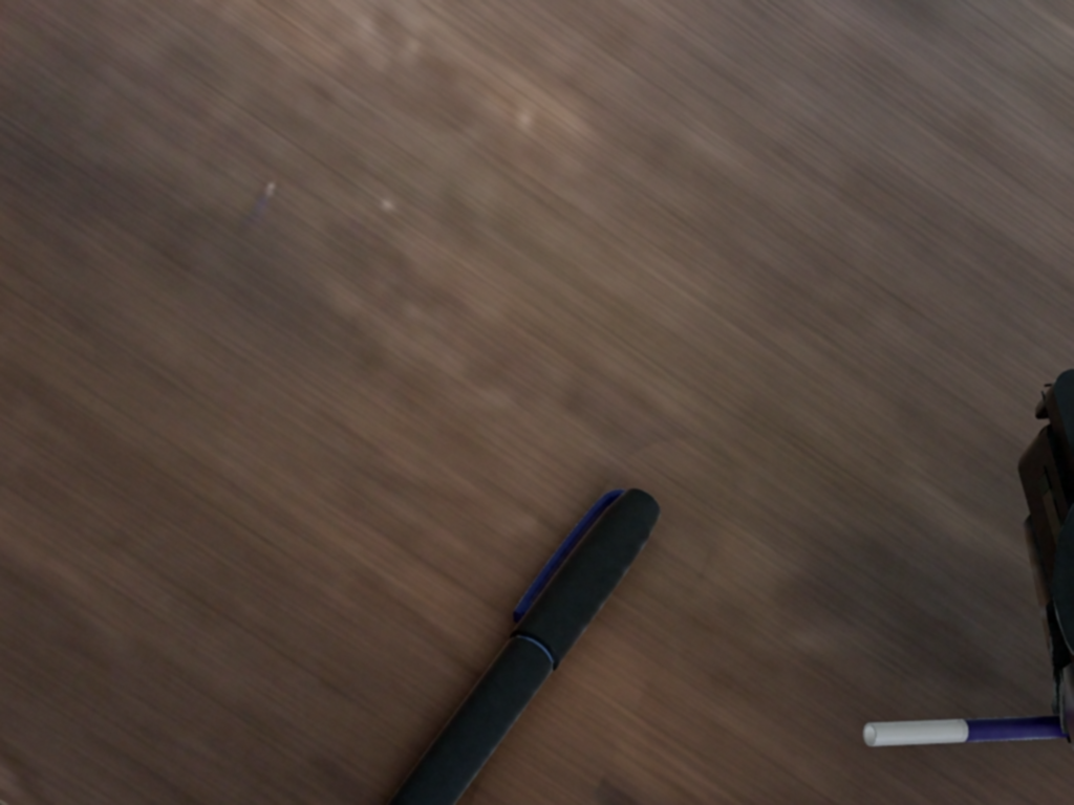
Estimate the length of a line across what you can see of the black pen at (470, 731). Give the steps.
Actual size ≈ 1.2 cm
Opposite edges: (451, 717), (494, 748)
Size in the image = sqrt((494 - 451)^2 + (748 - 717)^2) = 53 px
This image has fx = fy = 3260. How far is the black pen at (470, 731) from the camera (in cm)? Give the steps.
Distance = focal length * actual size / size in the image = 3260 * 1.2 / 53 = 73.8 cm
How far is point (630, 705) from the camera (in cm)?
78.1
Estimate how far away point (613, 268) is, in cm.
83.2
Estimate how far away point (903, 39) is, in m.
0.908
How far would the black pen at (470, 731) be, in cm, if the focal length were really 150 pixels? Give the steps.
Distance = focal length * actual size / size in the image = 150 * 1.2 / 53 = 3.4 cm
